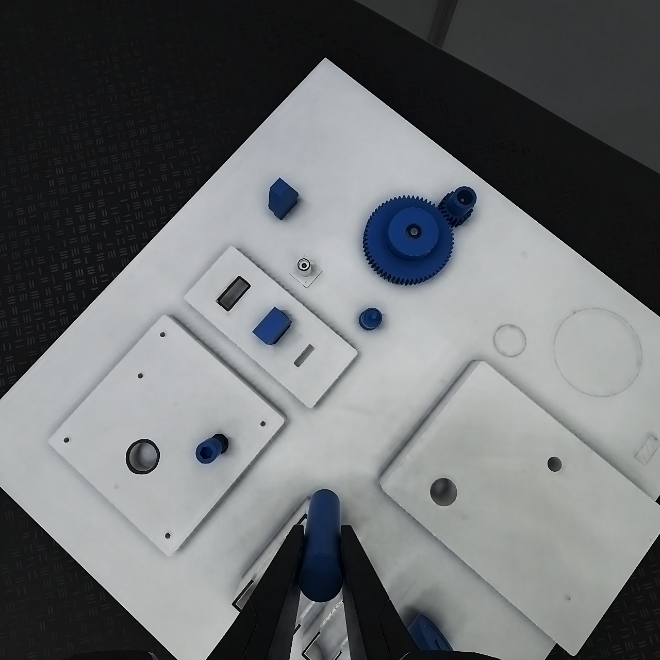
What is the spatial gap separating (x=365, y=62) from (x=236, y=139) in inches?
4.79

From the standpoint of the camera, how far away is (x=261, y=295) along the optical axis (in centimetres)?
18.9

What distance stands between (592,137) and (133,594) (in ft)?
1.52

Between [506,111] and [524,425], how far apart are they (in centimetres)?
23.8

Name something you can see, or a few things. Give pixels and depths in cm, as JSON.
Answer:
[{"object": "small blue block", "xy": [278, 203], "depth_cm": 18.3}, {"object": "small blue cylinder", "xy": [210, 450], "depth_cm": 16.6}, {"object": "large blue gear", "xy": [396, 263], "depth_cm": 19.0}, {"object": "blue peg", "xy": [323, 545], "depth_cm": 10.2}, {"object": "small blue gear", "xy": [455, 212], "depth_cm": 18.9}]

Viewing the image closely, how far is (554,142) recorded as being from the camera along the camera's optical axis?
0.22 meters

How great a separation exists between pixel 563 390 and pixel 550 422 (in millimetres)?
31

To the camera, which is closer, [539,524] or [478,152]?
[539,524]

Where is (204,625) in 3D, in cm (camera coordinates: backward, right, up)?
(-17.8, -8.0, -18.9)

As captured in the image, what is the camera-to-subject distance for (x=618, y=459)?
189 mm

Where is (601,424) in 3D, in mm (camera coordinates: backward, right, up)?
(-191, 187, -65)

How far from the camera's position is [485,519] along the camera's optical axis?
17.2 centimetres

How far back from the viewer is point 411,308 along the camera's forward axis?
19.8cm

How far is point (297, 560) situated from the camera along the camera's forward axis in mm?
96

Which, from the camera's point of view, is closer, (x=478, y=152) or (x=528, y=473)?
(x=528, y=473)

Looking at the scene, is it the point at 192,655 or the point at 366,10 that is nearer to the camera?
the point at 192,655

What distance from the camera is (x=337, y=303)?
0.20 metres

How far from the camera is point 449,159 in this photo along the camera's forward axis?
20.8 centimetres
